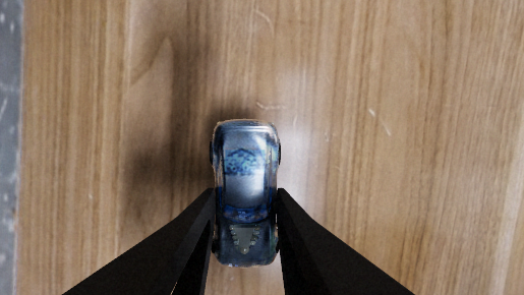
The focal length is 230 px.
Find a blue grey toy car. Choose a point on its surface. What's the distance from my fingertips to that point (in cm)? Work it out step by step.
Where the fingertips would meet: at (245, 198), depth ≈ 11.5 cm
Blue grey toy car: at (235, 241), depth ≈ 11.0 cm
Ahead = object depth - fingertip depth = 11.0 - 11.5 = -0.5 cm
Right of the fingertips ≈ -0.5 cm
Down from the fingertips ≈ 2.0 cm
Straight-line distance = sqrt(ahead^2 + right^2 + down^2) = sqrt((-0.5)^2 + (-0.5)^2 + 2.0^2) = 2.1 cm
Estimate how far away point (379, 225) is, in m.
0.16
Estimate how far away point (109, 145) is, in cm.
15.6
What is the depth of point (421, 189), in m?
0.16
